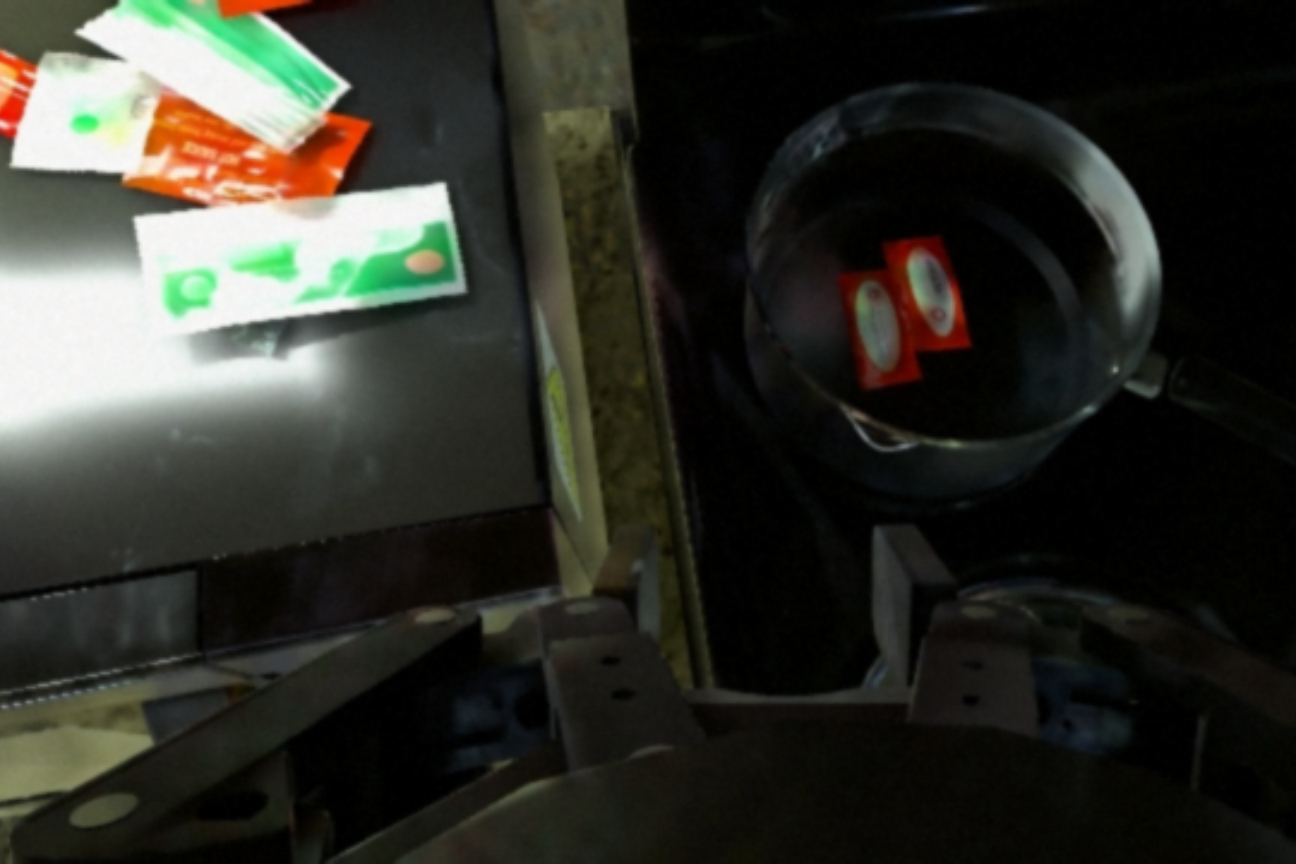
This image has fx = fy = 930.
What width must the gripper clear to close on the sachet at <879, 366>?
3.4 centimeters

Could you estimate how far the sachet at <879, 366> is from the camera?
51.9 centimeters

